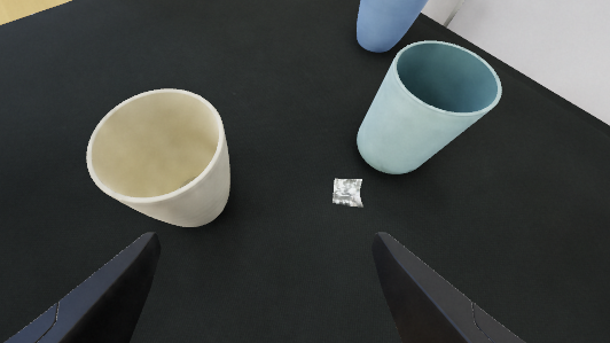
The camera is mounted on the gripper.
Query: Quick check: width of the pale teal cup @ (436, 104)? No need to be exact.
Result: Something like 3 inches.
